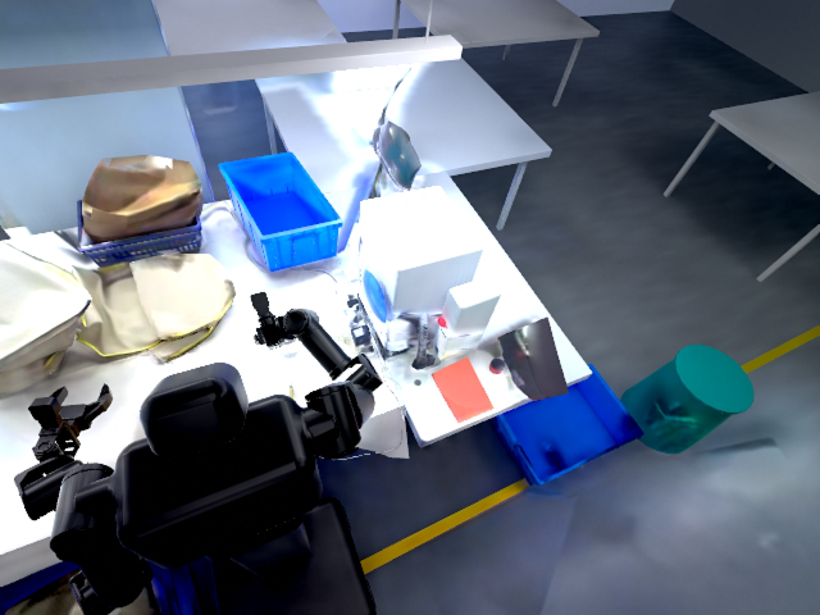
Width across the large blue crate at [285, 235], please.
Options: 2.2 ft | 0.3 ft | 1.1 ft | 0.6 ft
1.1 ft

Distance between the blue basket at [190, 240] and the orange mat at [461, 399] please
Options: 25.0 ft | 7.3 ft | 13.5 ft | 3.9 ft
3.9 ft

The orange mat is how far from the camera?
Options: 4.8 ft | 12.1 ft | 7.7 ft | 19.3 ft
4.8 ft

